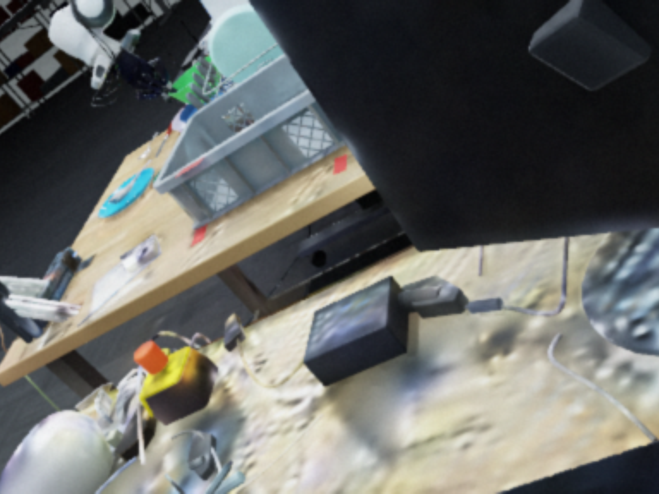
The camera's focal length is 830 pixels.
<question>I want to know how far the spot at pixel (273, 163) is from the camera. Answer in a sentence.</question>
<answer>From where the picture was taken, the spot at pixel (273, 163) is about 1.46 meters away.</answer>
<question>What is the direct line distance between the spot at pixel (21, 14) and the grey plastic bin at (277, 158)? Answer in a sentence.</question>
<answer>From the spot at pixel (21, 14) to the grey plastic bin at (277, 158) it is 1.44 meters.</answer>
<question>How far does the bright blue plate at (105, 211) lie from the point of view of this shot? Answer in a sentence.</question>
<answer>The bright blue plate at (105, 211) is at a depth of 2.05 meters.</answer>
<question>How far apart, point to point, are the spot at pixel (258, 108) and the bright blue plate at (105, 211)? Answer in a sentence.</question>
<answer>The vector from the spot at pixel (258, 108) to the bright blue plate at (105, 211) has a length of 0.57 meters.</answer>
